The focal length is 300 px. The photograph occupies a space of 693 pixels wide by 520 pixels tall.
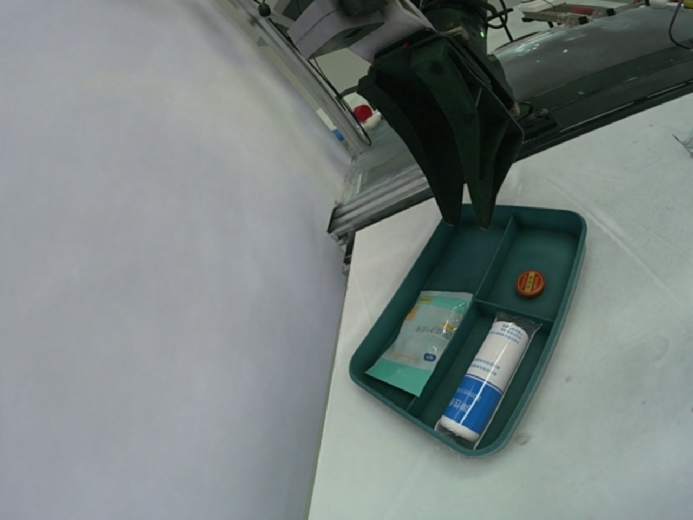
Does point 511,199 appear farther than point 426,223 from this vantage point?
No

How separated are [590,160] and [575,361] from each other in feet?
0.791

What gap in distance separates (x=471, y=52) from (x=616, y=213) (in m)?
0.211

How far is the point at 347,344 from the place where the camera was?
0.320 meters

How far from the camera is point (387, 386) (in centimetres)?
25.3

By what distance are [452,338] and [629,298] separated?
0.502 ft

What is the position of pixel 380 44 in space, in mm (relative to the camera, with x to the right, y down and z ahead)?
(22, -138, 157)

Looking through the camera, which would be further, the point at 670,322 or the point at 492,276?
the point at 492,276

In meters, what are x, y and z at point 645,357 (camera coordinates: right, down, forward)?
(0.208, 0.068, 0.127)

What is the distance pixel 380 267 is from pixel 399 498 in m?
0.261

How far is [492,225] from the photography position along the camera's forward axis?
0.295 metres

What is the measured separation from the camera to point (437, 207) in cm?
37.9

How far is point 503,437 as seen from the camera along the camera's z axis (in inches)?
5.64

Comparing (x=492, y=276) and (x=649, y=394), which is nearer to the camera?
(x=649, y=394)

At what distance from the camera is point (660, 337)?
0.406ft

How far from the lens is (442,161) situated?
202mm

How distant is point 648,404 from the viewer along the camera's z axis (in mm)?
107

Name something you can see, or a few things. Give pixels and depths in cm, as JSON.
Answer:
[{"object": "small teal packet", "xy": [399, 369], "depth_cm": 23.8}]
